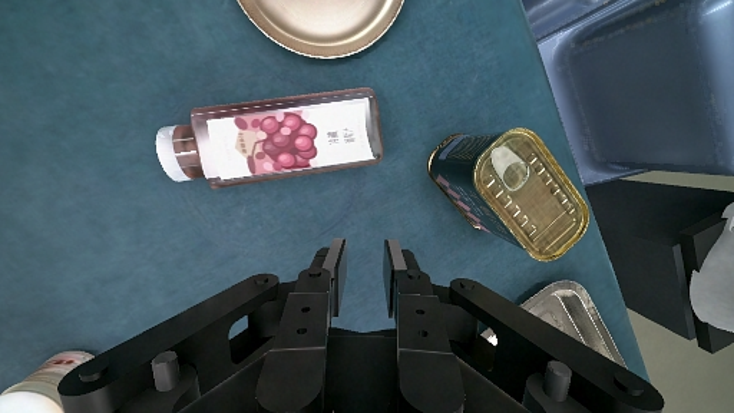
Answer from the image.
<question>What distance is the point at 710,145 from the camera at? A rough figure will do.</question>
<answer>0.32 m</answer>
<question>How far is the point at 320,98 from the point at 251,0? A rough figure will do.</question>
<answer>0.10 m</answer>
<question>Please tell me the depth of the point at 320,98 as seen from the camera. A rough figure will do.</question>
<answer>0.22 m</answer>
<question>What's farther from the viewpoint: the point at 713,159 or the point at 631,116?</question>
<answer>the point at 631,116</answer>
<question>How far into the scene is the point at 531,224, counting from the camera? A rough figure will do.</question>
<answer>0.21 m</answer>
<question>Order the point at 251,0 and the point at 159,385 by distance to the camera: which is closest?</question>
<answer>the point at 159,385</answer>
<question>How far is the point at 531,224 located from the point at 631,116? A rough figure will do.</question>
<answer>0.31 m</answer>
